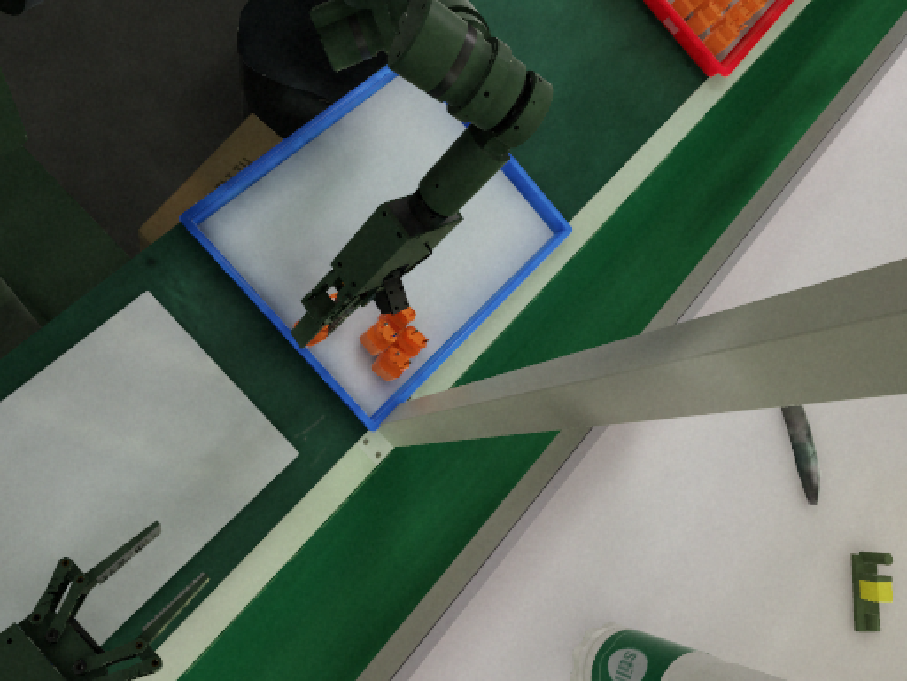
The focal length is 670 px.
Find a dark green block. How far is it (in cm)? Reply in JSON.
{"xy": [865, 605], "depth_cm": 50.5}
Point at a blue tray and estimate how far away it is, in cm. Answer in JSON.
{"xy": [528, 192], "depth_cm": 99.7}
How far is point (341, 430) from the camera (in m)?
0.864
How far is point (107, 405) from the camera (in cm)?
77.3
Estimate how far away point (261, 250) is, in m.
0.855
